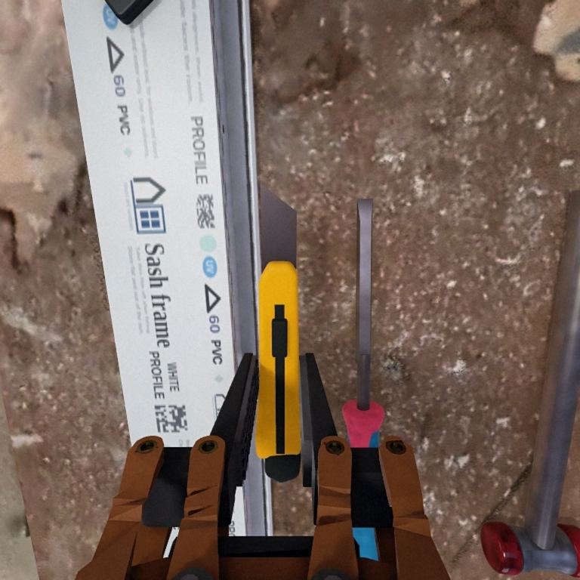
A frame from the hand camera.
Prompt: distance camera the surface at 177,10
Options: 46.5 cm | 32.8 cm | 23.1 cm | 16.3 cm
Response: 16.3 cm

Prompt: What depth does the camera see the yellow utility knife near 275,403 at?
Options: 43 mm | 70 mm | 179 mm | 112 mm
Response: 179 mm

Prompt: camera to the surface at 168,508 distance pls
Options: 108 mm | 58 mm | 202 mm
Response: 108 mm

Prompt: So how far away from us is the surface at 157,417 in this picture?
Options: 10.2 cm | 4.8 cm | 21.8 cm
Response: 21.8 cm

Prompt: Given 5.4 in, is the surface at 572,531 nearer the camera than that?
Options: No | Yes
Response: No

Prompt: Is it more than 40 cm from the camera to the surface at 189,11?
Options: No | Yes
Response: No

